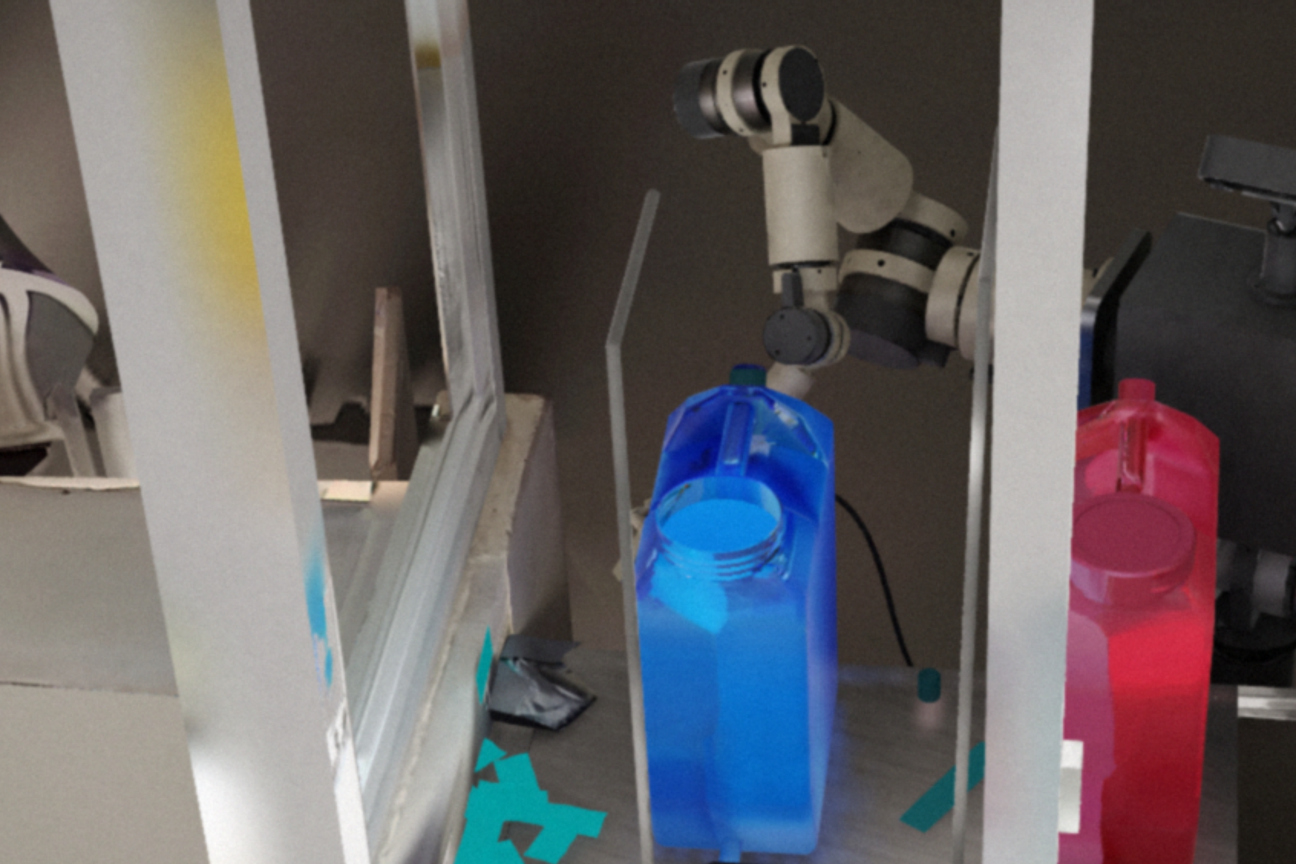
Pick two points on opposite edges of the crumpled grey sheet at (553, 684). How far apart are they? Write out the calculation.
Actual span ≈ 10.4 cm
Edge pixels: (494, 676), (592, 690)
Span in the image = √((592 - 494)² + (690 - 676)²) = 99 px
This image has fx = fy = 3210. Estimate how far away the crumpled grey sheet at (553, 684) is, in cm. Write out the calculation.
Depth = focal length × actual span / span in the image = 3210 × 10.4 / 99 = 337.2 cm
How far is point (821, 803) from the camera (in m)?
3.17
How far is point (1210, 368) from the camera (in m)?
3.19
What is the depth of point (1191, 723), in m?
2.91
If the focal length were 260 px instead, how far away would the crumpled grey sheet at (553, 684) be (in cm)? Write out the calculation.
Depth = focal length × actual span / span in the image = 260 × 10.4 / 99 = 27.3 cm
